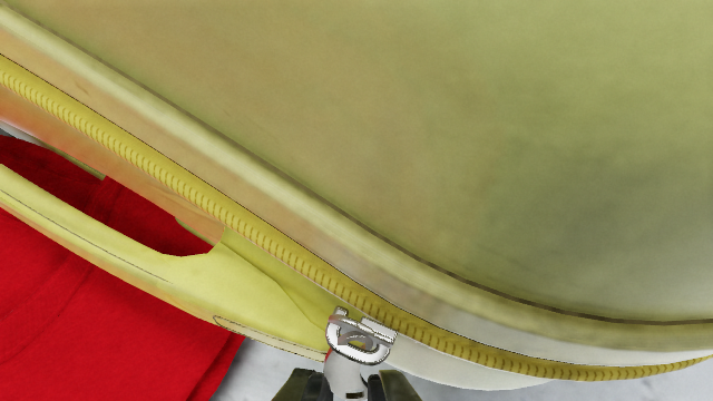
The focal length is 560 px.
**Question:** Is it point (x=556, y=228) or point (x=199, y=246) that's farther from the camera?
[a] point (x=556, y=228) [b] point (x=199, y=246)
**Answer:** [b] point (x=199, y=246)

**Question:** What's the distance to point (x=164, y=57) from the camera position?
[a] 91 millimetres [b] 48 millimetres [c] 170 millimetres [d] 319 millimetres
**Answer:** [a] 91 millimetres

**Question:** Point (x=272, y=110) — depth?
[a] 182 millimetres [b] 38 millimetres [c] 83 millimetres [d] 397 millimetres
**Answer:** [c] 83 millimetres

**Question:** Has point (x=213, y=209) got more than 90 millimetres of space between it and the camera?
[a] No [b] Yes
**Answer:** [b] Yes

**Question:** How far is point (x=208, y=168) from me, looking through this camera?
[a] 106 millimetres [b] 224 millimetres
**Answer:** [a] 106 millimetres

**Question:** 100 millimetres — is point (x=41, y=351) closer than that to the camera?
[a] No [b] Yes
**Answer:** [a] No

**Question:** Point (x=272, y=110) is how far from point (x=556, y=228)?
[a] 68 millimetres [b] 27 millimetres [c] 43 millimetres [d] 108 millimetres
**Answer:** [c] 43 millimetres

